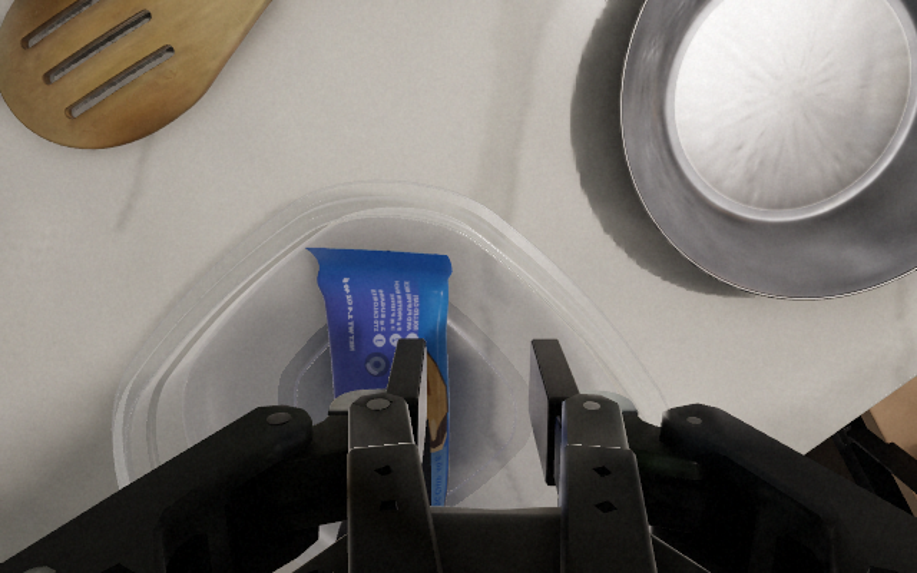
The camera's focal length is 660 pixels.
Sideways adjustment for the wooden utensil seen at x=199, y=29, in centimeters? Left 9.2 centimeters.
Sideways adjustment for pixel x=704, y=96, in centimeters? Right 8.0 centimeters.
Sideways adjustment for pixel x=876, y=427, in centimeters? Right 30.1 centimeters.
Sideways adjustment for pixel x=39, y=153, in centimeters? Left 15.7 centimeters.
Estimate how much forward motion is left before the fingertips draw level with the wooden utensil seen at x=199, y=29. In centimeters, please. About 7.4 centimeters.
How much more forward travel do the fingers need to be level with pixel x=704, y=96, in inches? About 3.1 inches.
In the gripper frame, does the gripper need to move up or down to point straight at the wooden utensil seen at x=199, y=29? Up.
